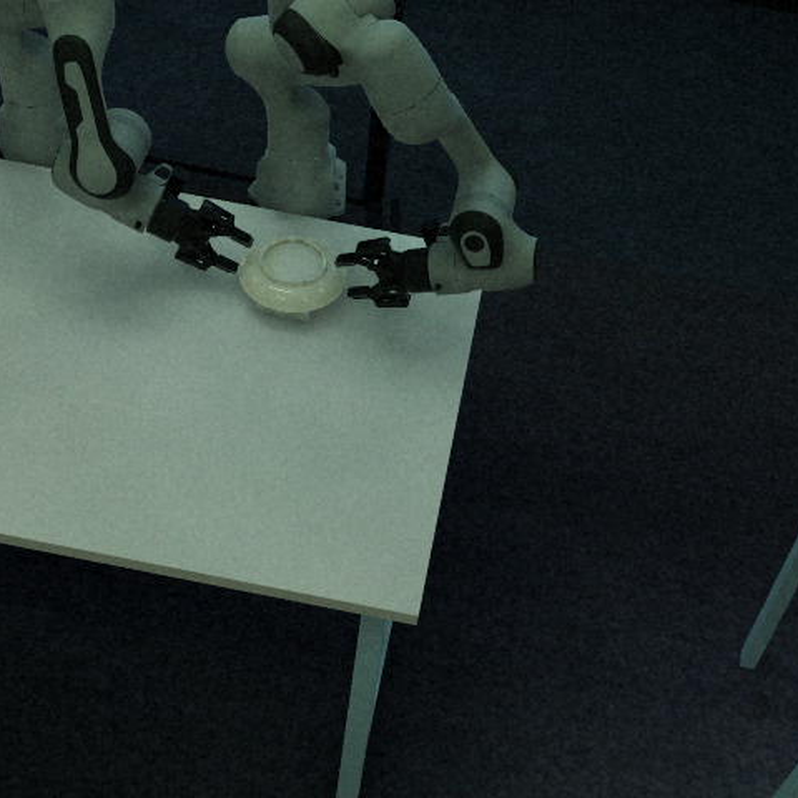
Prompt: Ignore everything else; how wide is the white plate at pixel (x=310, y=288)? Answer in a sentence.
Response: The white plate at pixel (x=310, y=288) measures 0.18 meters across.

